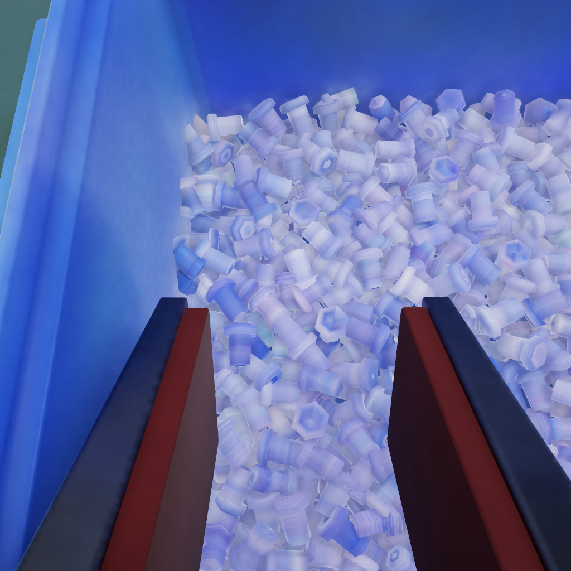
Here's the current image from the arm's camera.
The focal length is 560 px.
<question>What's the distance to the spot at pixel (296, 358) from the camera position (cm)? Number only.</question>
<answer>10.6</answer>
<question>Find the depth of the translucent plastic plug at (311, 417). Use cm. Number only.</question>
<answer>9.8</answer>
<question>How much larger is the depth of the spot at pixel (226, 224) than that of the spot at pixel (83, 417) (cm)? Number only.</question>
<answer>5.4</answer>
